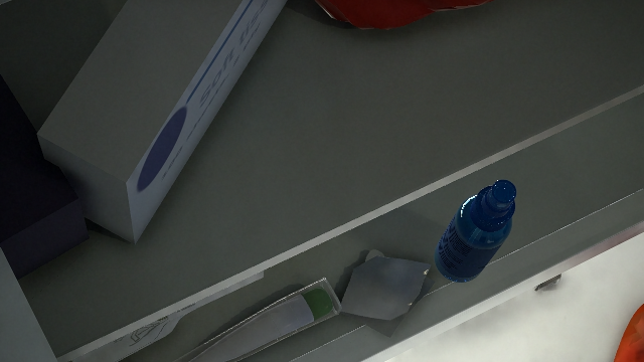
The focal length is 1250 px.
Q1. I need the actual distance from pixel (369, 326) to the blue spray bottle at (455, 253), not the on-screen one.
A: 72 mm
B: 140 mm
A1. A

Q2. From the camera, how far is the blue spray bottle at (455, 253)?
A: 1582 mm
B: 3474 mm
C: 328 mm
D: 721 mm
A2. D

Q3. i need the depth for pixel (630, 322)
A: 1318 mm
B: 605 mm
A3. A

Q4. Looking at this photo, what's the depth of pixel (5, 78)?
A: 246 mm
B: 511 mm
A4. B

